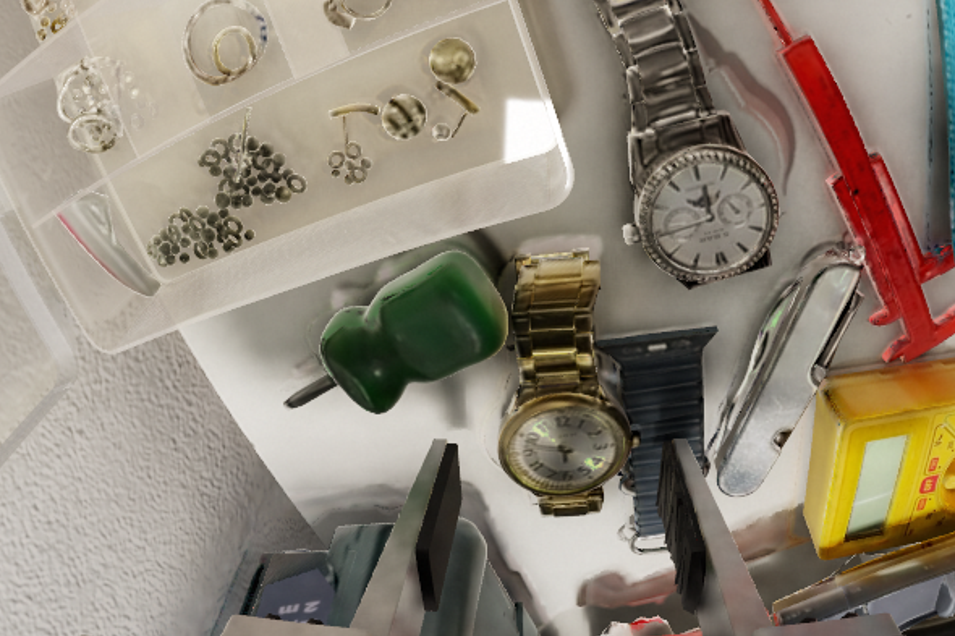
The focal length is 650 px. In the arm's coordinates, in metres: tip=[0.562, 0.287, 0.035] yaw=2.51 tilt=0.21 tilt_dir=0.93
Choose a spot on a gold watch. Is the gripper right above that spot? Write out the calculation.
Gold watch: pixel (583, 426)
Spot straight below the gripper: (559, 438)
Error right in the picture ≈ 0.007 m
Error up in the picture ≈ 0.004 m
Picture right, in the arm's axes = (cos(yaw), sin(yaw)) = (cos(2.51), sin(2.51)) = (-0.807, 0.590)
Picture up, in the arm's axes = (-sin(yaw), cos(yaw)) = (-0.590, -0.807)
Move = error right × picture right + error up × picture up = 0.007 × (-0.807, 0.590) + 0.004 × (-0.590, -0.807) = (-0.008, 0.001) m
New position = tip + move = (0.562, 0.287) + (-0.008, 0.001) = (0.554, 0.288) m
Length of the move = √((-0.008)² + 0.001²) = 0.008 m
Lined up (within 0.02 m)? 0.008 < 0.02, so yes
